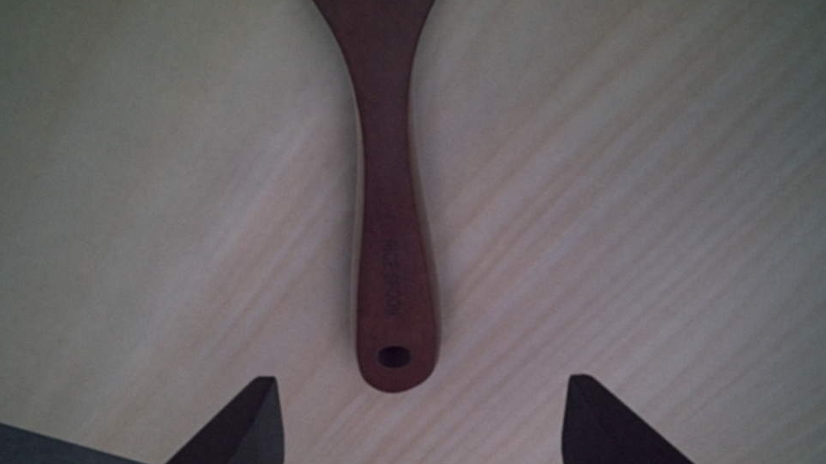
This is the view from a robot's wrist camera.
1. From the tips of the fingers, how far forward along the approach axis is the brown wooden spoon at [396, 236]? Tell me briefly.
About 6.9 cm.
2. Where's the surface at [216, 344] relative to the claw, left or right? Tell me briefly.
Pretty sure it's left.
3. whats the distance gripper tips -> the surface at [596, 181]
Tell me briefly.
Close to 10.2 cm.
